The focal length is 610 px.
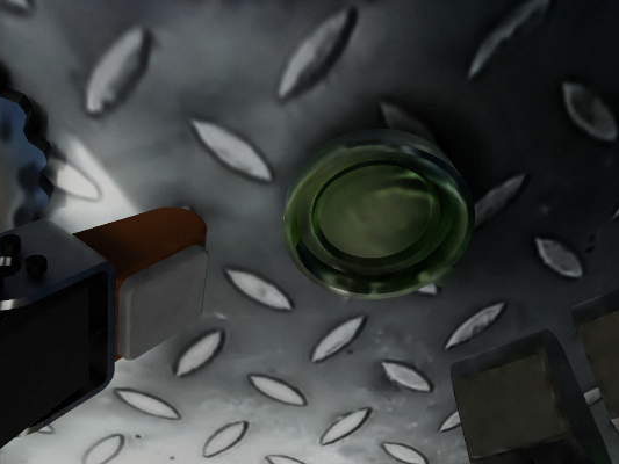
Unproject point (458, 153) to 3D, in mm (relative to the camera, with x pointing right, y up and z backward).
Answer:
(39, 21, -162)

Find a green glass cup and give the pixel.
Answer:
(335, 227)

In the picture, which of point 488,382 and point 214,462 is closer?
point 488,382

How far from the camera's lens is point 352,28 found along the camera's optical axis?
0.457ft

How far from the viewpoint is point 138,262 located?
0.130m

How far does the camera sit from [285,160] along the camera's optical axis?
0.159 meters

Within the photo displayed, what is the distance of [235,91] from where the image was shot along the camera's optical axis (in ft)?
0.481

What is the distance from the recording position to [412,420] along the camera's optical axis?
0.767 feet

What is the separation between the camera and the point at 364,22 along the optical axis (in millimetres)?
139

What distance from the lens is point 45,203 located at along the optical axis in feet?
0.510

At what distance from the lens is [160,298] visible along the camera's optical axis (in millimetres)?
135

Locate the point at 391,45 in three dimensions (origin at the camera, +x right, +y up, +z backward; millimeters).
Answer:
(19, 44, -143)

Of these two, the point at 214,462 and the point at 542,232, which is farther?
the point at 214,462

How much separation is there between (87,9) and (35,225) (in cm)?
4.8

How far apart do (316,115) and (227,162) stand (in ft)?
0.087

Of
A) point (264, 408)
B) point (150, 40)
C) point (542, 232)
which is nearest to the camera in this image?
point (150, 40)

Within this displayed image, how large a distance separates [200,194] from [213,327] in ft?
0.169

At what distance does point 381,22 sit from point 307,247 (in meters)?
0.064
